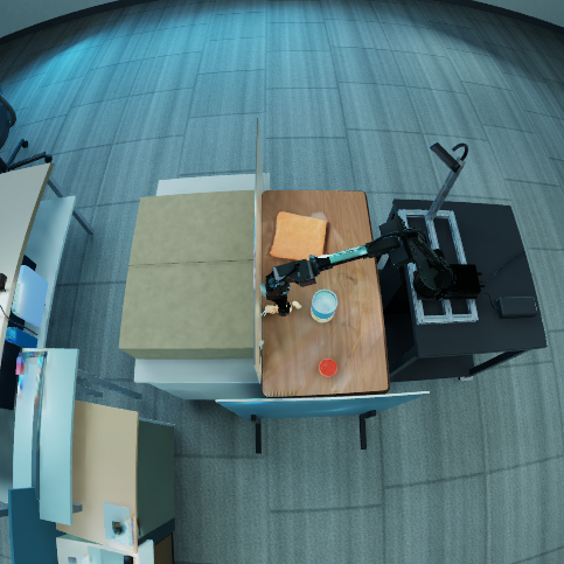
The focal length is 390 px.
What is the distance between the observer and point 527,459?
1.462 meters

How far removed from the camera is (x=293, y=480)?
1.481 m

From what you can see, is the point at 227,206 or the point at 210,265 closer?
the point at 210,265

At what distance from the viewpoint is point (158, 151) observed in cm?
221.6

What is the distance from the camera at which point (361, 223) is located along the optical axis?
115.9 centimetres

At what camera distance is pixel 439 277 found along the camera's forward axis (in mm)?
947

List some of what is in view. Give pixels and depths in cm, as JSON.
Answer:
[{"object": "cardboard sheet", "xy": [259, 347], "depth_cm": 97.2}, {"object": "orange towel", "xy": [290, 236], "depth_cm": 113.3}]

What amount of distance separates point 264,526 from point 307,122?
87.63 inches

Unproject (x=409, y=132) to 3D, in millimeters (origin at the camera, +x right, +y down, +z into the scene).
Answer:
(806, -961, 2258)

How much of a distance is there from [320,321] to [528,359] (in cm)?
134.3

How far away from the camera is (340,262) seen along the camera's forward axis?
2.679 ft

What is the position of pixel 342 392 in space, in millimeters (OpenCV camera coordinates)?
(156, 284, 956)

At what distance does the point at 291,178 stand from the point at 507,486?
1.949m

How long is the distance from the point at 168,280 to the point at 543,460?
1869 millimetres

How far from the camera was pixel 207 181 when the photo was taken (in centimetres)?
137.2

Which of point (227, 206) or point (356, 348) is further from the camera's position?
point (227, 206)

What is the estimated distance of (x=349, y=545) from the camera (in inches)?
53.33

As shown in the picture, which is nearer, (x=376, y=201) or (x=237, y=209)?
(x=237, y=209)
